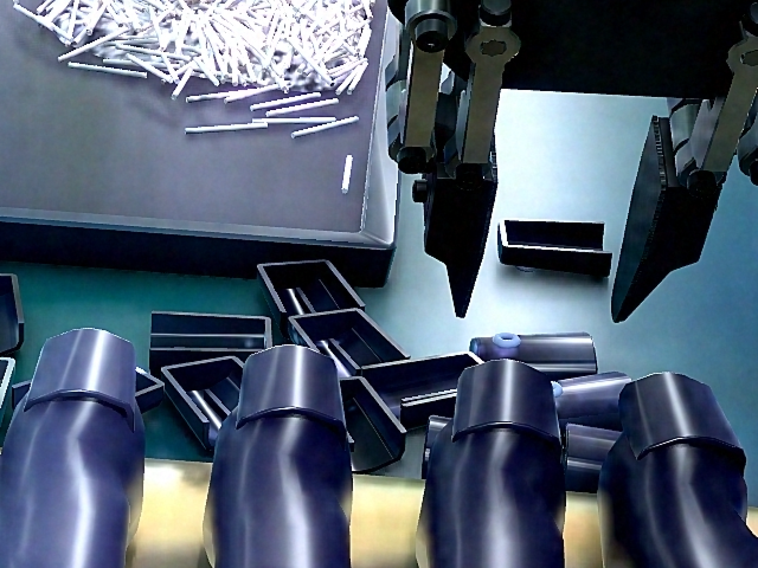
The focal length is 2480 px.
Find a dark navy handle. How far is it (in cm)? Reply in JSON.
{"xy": [483, 512], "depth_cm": 45.0}
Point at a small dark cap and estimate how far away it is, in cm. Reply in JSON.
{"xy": [560, 247], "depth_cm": 64.8}
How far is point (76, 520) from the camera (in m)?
0.439
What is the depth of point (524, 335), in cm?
58.8
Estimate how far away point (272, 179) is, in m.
0.682
